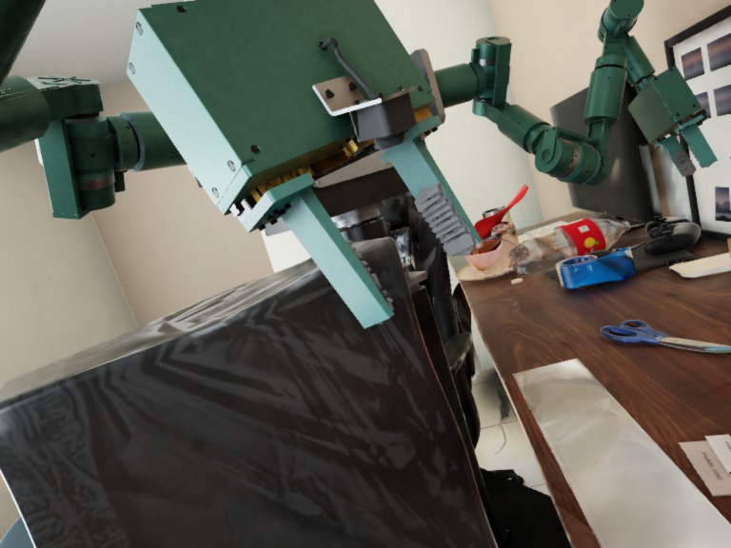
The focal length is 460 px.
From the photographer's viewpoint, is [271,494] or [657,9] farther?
[657,9]

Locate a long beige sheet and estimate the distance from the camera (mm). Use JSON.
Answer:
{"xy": [617, 474], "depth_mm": 452}

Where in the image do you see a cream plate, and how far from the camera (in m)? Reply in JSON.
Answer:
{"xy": [465, 276], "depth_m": 1.396}

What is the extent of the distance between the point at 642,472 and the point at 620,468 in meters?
0.02

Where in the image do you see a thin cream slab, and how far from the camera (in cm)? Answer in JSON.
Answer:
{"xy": [686, 267], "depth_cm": 90.2}

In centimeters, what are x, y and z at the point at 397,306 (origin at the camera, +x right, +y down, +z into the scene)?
(2.8, 2.9, 39.9)

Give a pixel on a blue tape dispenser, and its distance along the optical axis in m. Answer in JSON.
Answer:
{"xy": [621, 261], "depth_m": 0.972}

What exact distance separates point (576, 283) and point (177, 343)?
2.963ft

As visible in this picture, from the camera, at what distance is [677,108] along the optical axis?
78.1 cm

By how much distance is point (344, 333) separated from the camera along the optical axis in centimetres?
37.6

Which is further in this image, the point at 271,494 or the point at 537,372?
the point at 537,372

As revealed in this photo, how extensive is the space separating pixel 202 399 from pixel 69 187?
398 millimetres

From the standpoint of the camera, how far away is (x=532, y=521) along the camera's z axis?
1036 mm

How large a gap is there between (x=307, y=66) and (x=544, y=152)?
2.221 feet

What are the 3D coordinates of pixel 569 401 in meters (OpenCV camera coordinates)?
(0.266, 0.167, 0.597)

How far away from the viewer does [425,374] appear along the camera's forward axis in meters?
0.41

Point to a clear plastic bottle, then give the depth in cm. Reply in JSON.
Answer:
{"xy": [602, 237], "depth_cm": 118.2}

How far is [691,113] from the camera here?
0.78m

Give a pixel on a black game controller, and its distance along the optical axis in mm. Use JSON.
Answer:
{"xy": [665, 244], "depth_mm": 1027}

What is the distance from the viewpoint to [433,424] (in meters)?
0.41

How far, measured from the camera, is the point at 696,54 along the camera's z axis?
0.95 meters

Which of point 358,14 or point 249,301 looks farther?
point 249,301

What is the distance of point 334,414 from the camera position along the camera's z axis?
370mm
